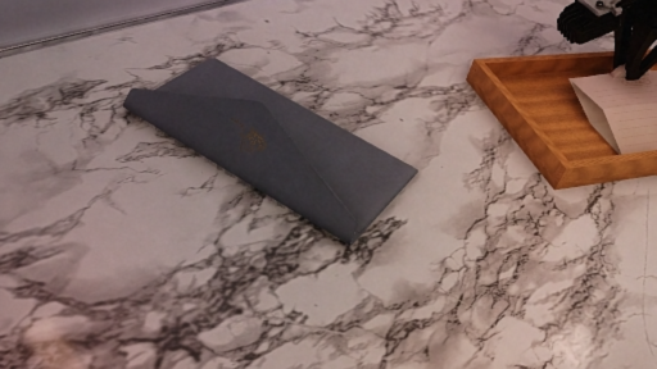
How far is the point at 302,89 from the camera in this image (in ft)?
2.016

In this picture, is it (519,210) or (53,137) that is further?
(519,210)

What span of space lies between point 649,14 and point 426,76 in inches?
8.11

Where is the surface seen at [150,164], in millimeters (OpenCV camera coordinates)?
(-134, -15, 508)

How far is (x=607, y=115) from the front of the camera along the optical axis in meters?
0.622

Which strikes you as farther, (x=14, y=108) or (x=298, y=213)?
(x=14, y=108)

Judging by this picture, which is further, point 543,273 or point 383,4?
point 383,4

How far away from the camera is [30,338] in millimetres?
388

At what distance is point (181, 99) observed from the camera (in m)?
0.524

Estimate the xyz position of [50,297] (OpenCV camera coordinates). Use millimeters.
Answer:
(-169, 69, 410)

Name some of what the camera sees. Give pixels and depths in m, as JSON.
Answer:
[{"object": "wooden tray wall", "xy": [515, 117], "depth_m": 0.611}, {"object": "grey envelope", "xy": [187, 104], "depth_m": 0.522}]

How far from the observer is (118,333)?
401 millimetres

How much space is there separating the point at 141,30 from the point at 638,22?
0.460 meters

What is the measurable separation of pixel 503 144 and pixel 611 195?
10.1 centimetres

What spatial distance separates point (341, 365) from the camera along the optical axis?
0.412 m

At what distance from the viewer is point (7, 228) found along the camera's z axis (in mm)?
441

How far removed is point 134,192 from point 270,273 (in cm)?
11.8

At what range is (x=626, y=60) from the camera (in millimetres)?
656
